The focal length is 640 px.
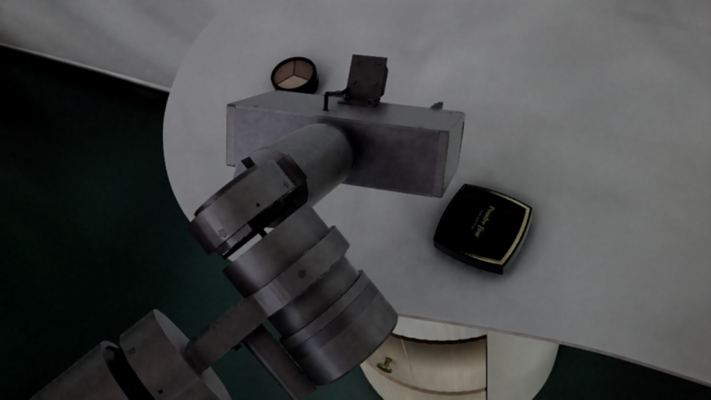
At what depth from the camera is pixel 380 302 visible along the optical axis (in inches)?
11.36

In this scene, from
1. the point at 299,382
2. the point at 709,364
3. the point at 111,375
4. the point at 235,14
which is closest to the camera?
the point at 111,375

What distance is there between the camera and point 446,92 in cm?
64.6

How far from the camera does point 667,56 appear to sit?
62.2 cm

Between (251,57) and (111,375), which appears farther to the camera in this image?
(251,57)

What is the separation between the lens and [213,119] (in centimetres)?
68.2

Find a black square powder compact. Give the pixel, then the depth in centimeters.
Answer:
[487,235], 52.3 centimeters

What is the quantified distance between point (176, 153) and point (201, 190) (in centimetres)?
6.3

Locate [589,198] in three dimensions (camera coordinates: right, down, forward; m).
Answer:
(0.204, -0.001, 0.552)

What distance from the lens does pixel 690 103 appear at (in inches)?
23.14

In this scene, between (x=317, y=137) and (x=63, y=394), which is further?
(x=317, y=137)

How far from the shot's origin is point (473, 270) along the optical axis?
0.534 metres

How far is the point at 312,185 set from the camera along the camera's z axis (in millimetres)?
325

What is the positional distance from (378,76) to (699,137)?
0.307 metres

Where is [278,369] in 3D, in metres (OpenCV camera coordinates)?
(-0.035, 0.076, 0.287)

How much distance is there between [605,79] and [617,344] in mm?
271

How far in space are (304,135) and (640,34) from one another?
44.7cm

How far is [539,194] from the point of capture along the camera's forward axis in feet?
1.845
